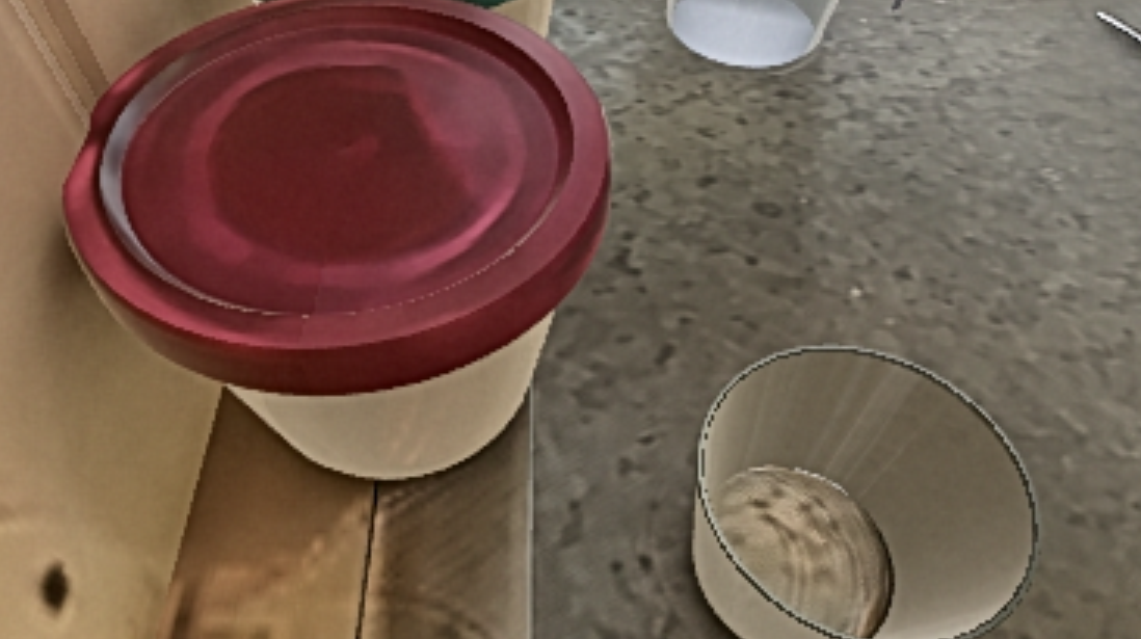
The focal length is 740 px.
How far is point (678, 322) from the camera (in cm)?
26.2
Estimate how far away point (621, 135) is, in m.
0.314
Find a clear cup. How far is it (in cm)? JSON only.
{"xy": [880, 531], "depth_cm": 21.7}
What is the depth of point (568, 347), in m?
0.255
